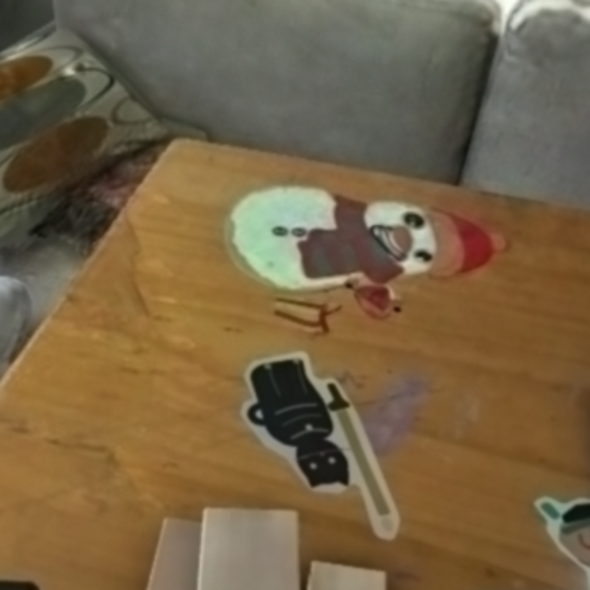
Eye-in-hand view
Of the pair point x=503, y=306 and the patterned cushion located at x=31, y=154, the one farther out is the patterned cushion located at x=31, y=154.
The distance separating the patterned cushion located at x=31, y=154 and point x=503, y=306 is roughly 98.7 centimeters.
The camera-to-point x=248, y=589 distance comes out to 15.6 centimeters.
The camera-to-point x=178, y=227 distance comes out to 37.3 centimeters.
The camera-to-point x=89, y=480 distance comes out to 25.2 centimeters.
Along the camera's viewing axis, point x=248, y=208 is 39.0 centimeters out.
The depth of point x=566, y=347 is 32.8 centimeters.
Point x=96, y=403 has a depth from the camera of 27.9 centimeters.
